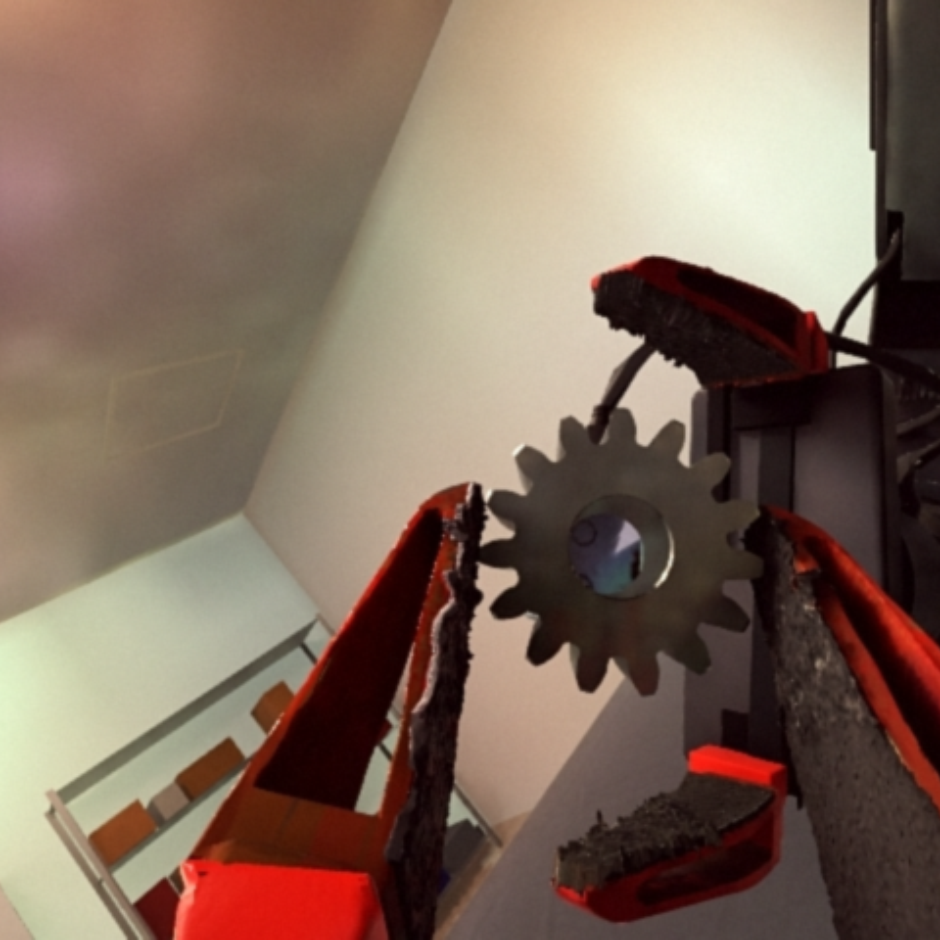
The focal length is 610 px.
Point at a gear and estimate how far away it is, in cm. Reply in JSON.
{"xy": [574, 613], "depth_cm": 8.8}
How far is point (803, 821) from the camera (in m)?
0.401
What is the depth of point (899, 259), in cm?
42.0
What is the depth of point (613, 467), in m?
0.092
